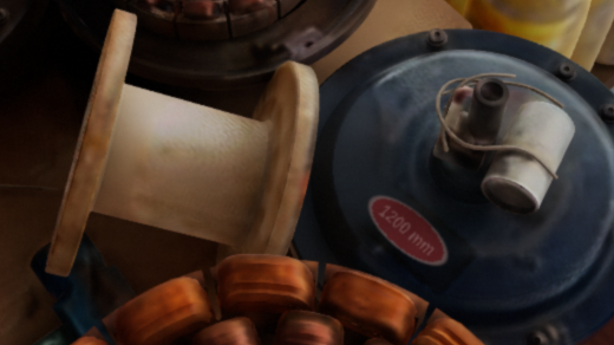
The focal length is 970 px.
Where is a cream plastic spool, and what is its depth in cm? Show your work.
Pixel: (200, 171)
Edge pixels: (78, 139), (303, 199)
Apparent span = sqrt((303 - 78)**2 + (199 - 139)**2) = 233 px
Physical span ~ 9.4 cm
Depth = focal length * physical span / apparent span = 970 * 9.4 / 233 = 39.1 cm
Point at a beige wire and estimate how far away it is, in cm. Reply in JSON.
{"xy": [464, 82], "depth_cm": 42.9}
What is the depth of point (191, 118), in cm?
43.0
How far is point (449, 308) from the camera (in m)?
0.43
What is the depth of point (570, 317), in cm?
43.9
